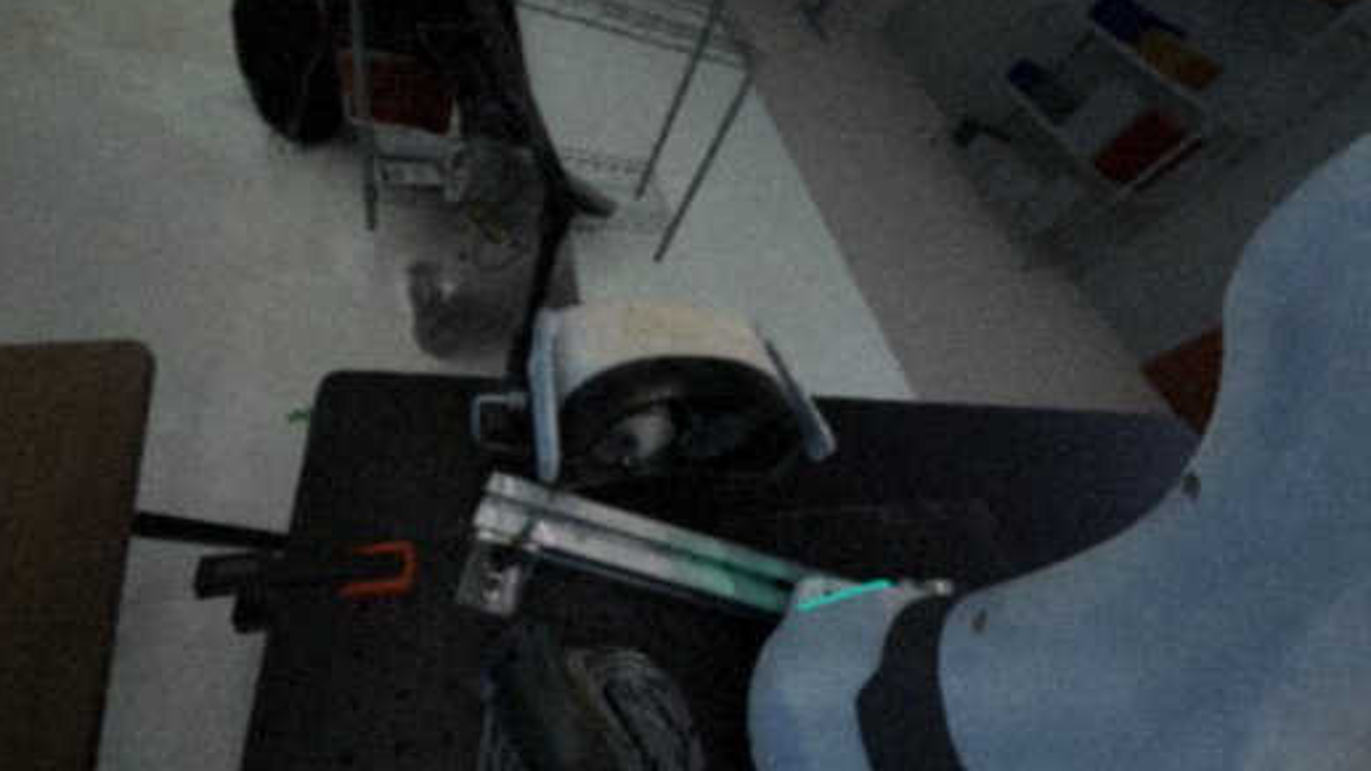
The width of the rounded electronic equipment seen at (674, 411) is 12.6cm.
